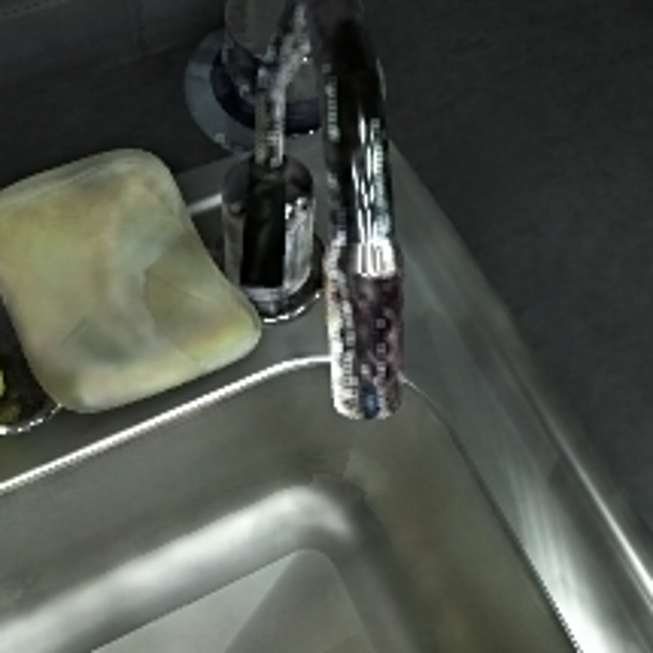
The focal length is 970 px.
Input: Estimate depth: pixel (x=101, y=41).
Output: 399 mm.
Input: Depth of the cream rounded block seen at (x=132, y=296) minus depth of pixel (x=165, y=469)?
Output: -63 mm.
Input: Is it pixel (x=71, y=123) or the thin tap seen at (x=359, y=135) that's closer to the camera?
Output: The thin tap seen at (x=359, y=135).
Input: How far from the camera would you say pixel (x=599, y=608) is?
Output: 325 mm.
